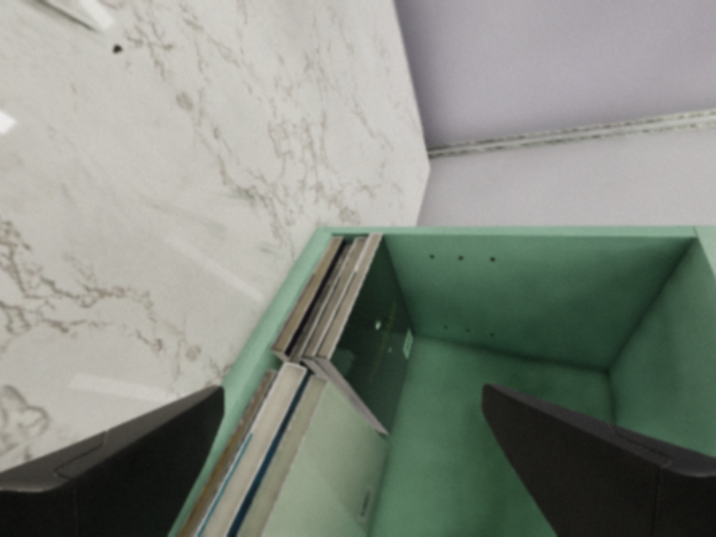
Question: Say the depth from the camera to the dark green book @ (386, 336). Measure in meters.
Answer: 0.349

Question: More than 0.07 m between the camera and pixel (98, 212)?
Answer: yes

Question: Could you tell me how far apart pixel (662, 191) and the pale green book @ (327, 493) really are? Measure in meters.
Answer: 0.803

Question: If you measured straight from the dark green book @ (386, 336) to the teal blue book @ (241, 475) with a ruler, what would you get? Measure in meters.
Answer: 0.197

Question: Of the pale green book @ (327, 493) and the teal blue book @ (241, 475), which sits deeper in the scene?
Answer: pale green book

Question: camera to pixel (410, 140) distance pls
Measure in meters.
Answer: 0.679

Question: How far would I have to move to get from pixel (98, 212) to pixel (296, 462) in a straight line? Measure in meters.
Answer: 0.208

